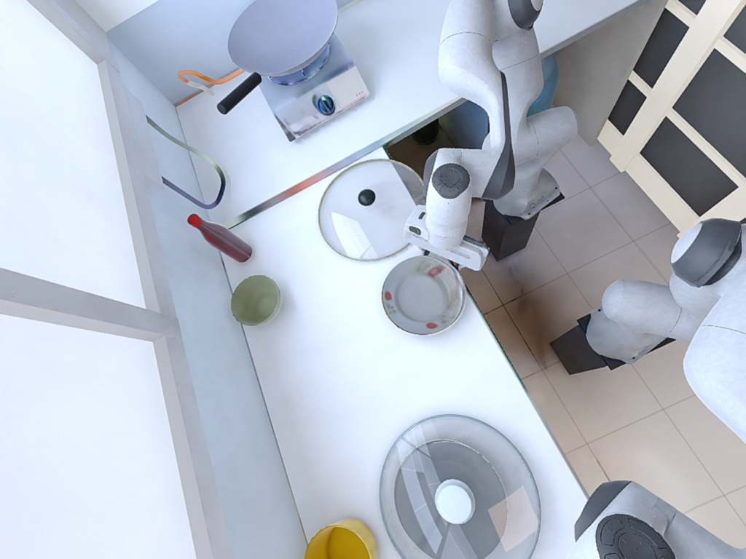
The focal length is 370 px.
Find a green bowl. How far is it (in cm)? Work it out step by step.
Location: (250, 297)
Edges: (256, 274), (256, 325)
Size in pixels = 325 - 274 = 51 px
True size: about 14.1 cm
Depth = focal length * true size / size in pixels = 370 * 14.1 / 51 = 102.3 cm
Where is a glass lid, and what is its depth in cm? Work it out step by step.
Location: (440, 480)
Edges: (379, 486), (536, 486)
Size in pixels = 536 - 379 = 157 px
True size: about 31.8 cm
Depth = focal length * true size / size in pixels = 370 * 31.8 / 157 = 74.9 cm
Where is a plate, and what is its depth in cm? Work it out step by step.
Location: (428, 284)
Edges: (381, 295), (466, 295)
Size in pixels = 466 - 381 = 85 px
True size: about 20.3 cm
Depth = focal length * true size / size in pixels = 370 * 20.3 / 85 = 88.4 cm
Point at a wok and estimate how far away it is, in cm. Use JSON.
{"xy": [300, 40], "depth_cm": 114.4}
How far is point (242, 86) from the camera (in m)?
0.98
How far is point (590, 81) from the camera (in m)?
1.54
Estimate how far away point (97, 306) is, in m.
0.53
